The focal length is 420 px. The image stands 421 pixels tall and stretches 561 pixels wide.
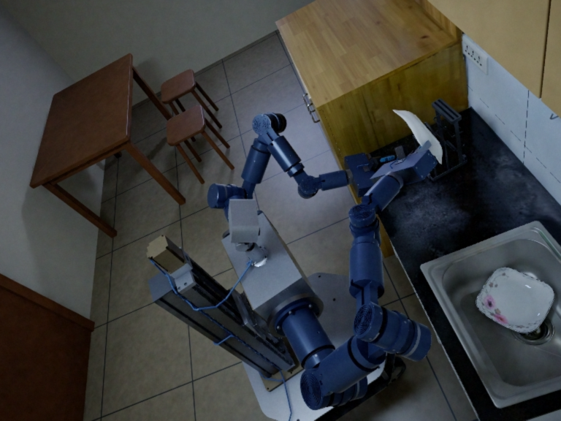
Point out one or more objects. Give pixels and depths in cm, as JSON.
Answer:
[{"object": "metal dish rack", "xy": [448, 112], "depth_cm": 132.8}, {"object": "brown wooden cabinet", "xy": [320, 113], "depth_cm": 147.4}, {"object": "white power socket", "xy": [477, 57], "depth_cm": 133.7}, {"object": "white plate", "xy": [424, 133], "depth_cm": 114.1}]

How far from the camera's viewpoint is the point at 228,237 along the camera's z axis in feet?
4.444

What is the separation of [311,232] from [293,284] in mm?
1397

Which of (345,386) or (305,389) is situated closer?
(345,386)

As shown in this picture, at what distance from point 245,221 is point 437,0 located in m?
0.641

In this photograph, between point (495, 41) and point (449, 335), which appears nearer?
point (495, 41)

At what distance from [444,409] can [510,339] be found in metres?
0.675

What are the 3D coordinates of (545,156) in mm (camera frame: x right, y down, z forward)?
(763, -155, 1208)

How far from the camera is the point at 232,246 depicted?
1324 millimetres

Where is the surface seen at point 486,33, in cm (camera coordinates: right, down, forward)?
(28.1, -24.1, 57.1)

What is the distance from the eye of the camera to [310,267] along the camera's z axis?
7.914ft

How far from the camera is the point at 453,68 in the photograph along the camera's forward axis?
145.3 centimetres

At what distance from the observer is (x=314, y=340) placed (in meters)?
1.096

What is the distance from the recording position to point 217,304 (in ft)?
3.973

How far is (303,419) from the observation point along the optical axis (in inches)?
61.90

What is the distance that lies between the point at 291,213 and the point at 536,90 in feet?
7.255

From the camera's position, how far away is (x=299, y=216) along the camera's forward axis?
8.735 feet

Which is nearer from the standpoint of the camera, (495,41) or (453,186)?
(495,41)
